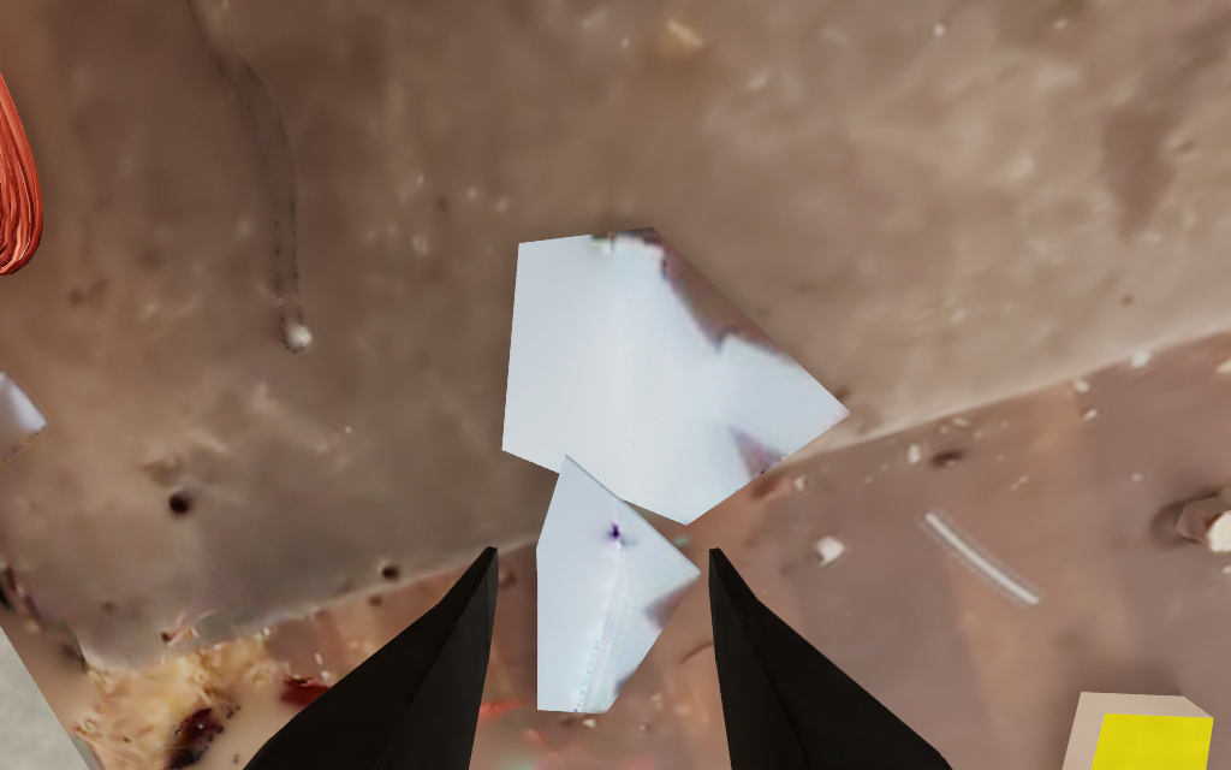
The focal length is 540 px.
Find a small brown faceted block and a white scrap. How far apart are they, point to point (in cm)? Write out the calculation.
Small brown faceted block: at (1203, 521), depth ~ 15.3 cm
White scrap: at (596, 567), depth ~ 16.3 cm
Offset across the image ~ 17.2 cm
Depth offset = 16.3 - 15.3 = 1.0 cm
Distance = sqrt(offset across the image**2 + depth offset**2) = sqrt(17.2**2 + 1.0**2) = 17.2 cm
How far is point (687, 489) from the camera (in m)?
0.160
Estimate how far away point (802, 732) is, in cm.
8.6
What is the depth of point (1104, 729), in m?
0.162
